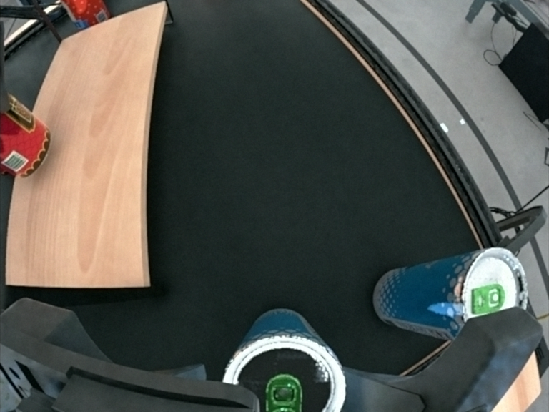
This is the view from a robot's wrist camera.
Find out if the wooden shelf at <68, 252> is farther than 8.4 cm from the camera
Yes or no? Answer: Yes
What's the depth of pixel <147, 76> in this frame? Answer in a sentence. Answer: The camera is separated from pixel <147, 76> by 25.7 cm.
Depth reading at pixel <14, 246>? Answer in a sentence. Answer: The picture puts pixel <14, 246> at a depth of 20.3 cm.
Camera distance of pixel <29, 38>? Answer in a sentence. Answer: From the viewpoint of this photo, pixel <29, 38> is 38.6 cm away.
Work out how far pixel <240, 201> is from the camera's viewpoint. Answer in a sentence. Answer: Pixel <240, 201> appears at a camera distance of 25.9 cm.
